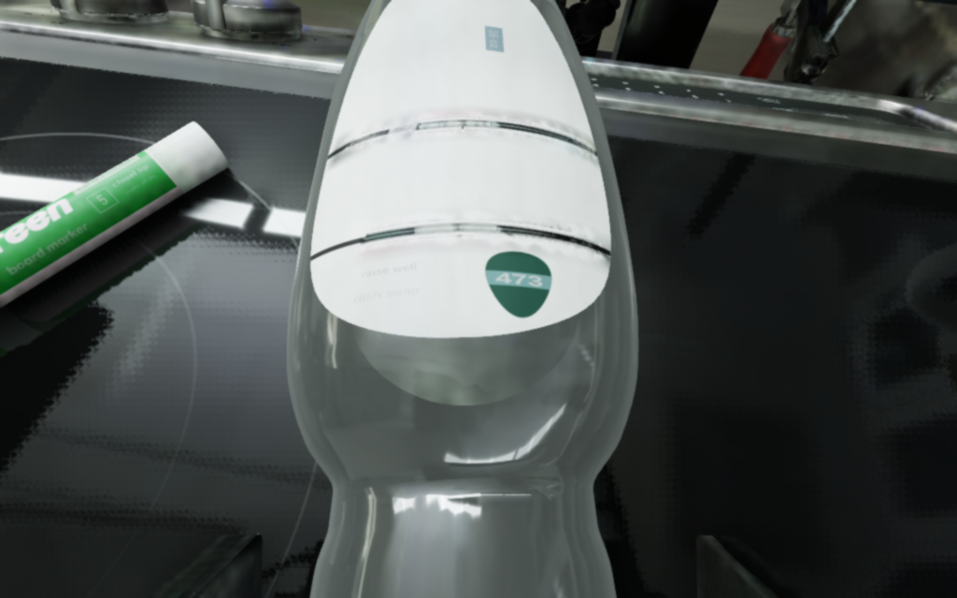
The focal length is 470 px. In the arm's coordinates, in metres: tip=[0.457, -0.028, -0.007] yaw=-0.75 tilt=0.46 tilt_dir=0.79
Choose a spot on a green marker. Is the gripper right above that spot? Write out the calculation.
Green marker: at (111, 199)
Where the gripper would land: (476, 549)
Error right in the picture ≈ -0.119 m
Error up in the picture ≈ 0.100 m
Picture right, in the arm's axes = (cos(yaw), sin(yaw)) = (cos(-0.75), sin(-0.75)) = (0.732, -0.682)
Picture up, in the arm's axes = (-sin(yaw), cos(yaw)) = (0.682, 0.732)
Move = error right × picture right + error up × picture up = -0.119 × (0.732, -0.682) + 0.100 × (0.682, 0.732) = (-0.019, 0.154) m
Target = tip + move = (0.457, -0.028) + (-0.019, 0.154) = (0.438, 0.126) m
Length of the move = √((-0.019)² + 0.154²) = 0.155 m
Lined up (within 0.02 m)? 0.155 ≥ 0.02, so no
